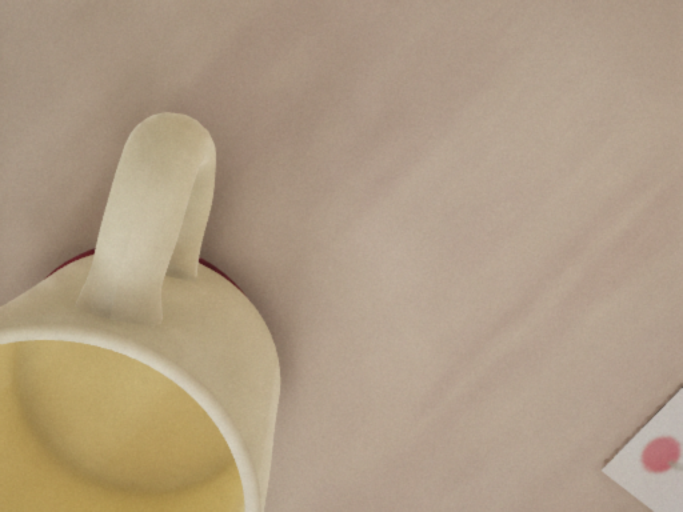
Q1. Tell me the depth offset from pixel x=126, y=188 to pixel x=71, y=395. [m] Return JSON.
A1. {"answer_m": 0.080}

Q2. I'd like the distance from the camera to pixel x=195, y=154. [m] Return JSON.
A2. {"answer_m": 0.162}

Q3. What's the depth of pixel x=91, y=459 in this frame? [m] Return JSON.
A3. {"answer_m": 0.238}

